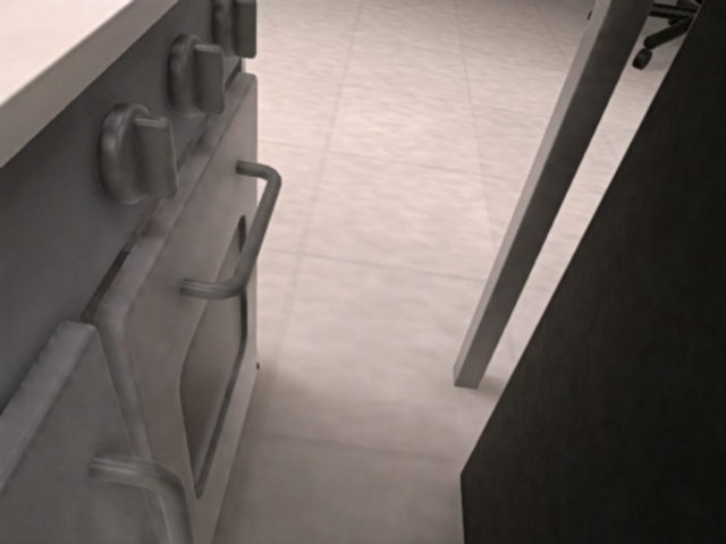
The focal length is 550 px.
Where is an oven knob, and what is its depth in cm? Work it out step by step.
Location: (148, 166)
Endpoints: (129, 103), (140, 200)
Apparent size = sqrt((140 - 129)^2 + (200 - 103)^2) = 98 px
Physical size: about 3.5 cm
Distance from the camera = focal length * physical size / apparent size = 550 * 3.5 / 98 = 19.6 cm
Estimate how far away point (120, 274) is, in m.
0.215
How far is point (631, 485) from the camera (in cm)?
27.4
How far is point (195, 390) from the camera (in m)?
0.348
